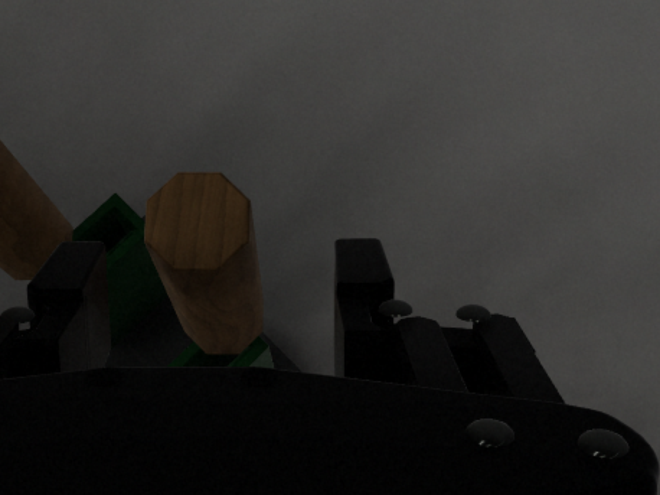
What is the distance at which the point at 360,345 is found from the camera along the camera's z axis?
138 millimetres

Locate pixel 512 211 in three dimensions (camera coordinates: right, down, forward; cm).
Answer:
(5.7, -1.1, 33.9)

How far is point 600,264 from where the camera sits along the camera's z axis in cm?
33.4

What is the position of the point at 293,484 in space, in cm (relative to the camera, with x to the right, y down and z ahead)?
(-0.3, 2.0, 9.3)

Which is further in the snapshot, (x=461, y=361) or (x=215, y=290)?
(x=215, y=290)

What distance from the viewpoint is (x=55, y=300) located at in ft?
0.48

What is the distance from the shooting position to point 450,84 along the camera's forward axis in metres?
0.35

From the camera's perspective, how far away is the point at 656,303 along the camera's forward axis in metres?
0.33

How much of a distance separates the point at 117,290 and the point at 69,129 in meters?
0.08

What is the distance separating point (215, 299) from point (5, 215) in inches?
1.74

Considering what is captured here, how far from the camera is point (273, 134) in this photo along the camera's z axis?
345 millimetres

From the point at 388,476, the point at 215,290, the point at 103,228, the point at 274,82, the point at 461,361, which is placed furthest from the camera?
the point at 274,82

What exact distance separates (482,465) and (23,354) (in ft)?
0.22

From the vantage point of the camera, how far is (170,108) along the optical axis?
0.35 metres

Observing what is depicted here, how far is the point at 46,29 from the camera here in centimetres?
35.5

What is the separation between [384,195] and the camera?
1.115ft

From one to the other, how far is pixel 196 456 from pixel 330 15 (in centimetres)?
27.7

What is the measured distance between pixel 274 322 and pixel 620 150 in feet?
0.40

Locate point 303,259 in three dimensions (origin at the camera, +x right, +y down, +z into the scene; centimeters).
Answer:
(-0.8, 0.4, 33.4)

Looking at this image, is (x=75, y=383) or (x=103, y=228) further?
(x=103, y=228)

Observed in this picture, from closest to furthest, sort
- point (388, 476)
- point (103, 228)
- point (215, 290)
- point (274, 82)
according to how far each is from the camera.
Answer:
point (388, 476) < point (215, 290) < point (103, 228) < point (274, 82)

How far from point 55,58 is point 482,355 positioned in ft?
0.83

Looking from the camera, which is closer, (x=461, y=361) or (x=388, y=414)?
(x=388, y=414)
